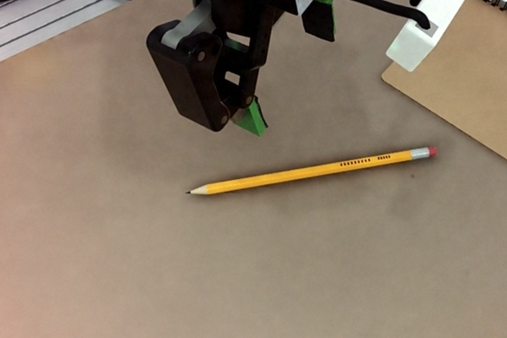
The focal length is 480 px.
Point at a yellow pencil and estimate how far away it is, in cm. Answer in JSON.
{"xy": [267, 178], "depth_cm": 33.8}
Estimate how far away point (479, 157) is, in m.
0.358
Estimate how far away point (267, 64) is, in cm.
39.5
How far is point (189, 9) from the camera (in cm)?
42.1
